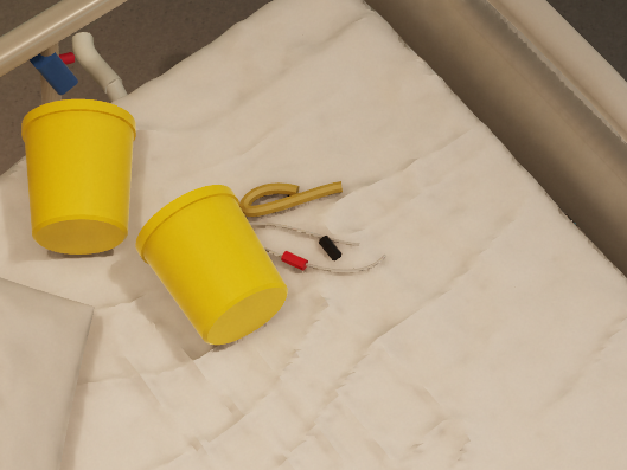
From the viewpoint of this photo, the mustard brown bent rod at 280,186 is 2.12 m away.
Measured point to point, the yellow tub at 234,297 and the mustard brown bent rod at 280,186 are 0.22 m apart.
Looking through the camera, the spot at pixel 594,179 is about 2.07 m away.
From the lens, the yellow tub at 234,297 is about 1.95 m away.
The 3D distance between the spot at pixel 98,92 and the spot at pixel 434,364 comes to 1.16 m.
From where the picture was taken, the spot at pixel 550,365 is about 1.99 m away.
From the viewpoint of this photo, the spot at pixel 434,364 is 2.01 m away.
